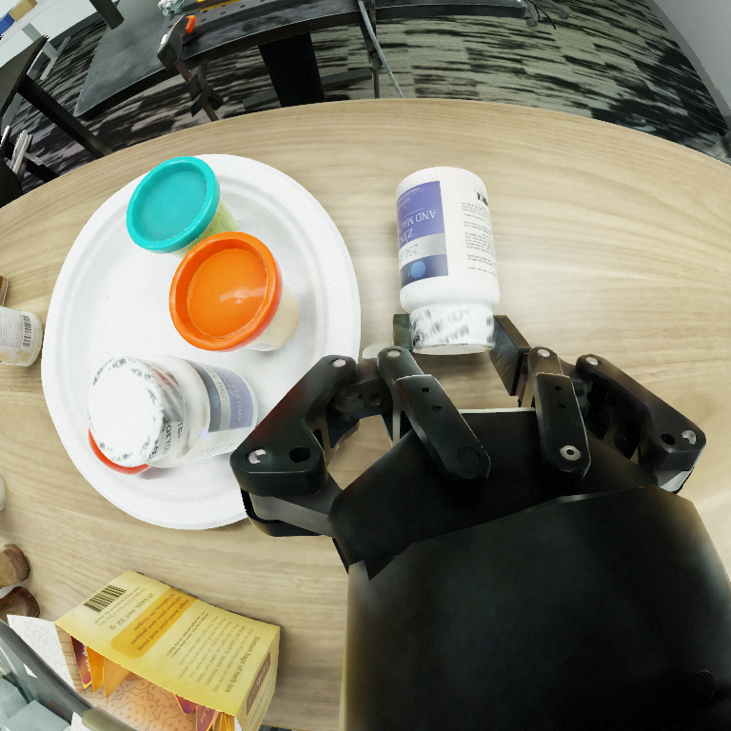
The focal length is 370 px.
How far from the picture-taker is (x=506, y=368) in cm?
14.2

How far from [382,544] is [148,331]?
0.197m

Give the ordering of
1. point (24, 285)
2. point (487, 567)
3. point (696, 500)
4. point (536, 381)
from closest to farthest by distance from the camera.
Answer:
point (487, 567), point (536, 381), point (696, 500), point (24, 285)

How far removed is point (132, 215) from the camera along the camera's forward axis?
5.61 inches

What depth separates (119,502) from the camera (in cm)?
17.0

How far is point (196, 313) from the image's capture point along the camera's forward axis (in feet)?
0.467

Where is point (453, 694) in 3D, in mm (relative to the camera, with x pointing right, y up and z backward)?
(9, -34, -26)

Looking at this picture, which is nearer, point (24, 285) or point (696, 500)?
point (696, 500)

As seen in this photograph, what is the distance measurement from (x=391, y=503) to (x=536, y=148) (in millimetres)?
235

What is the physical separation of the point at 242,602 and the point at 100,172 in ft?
1.096

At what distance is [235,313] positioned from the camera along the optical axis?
14.0cm

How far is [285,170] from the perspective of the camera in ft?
0.659

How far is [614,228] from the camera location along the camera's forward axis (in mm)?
186

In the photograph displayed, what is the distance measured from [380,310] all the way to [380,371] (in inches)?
2.99

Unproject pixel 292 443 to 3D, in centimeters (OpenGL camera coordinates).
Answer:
(-1.8, -1.9, -8.7)

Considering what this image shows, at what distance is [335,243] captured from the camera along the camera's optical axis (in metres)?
0.174

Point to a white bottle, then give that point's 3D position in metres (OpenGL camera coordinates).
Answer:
[453,257], at (0.036, 0.044, -0.142)

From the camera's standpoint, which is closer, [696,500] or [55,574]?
[696,500]
